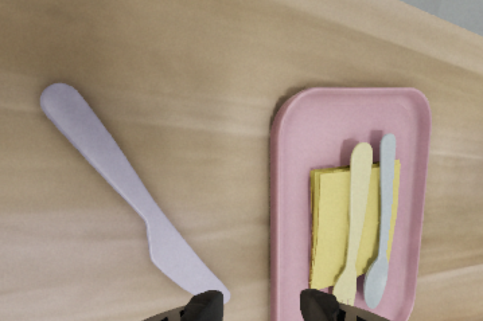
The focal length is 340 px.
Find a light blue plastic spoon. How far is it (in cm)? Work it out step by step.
Pixel: (372, 282)
Edges: (372, 308), (392, 134)
Size in pixels = √((392 − 372)² + (308 − 134)²) = 175 px
Physical size ≈ 16.0 cm
Depth = focal length × physical size ÷ size in pixels = 340 × 16.0 ÷ 175 = 31.1 cm
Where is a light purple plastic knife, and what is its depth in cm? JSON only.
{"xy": [129, 184], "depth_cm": 20.0}
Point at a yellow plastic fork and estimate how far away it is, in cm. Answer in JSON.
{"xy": [362, 151], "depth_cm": 26.5}
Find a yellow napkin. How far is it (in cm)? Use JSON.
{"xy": [332, 233], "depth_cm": 27.3}
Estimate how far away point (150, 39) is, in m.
0.20
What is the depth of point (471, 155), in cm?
38.9
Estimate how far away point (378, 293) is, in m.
0.32
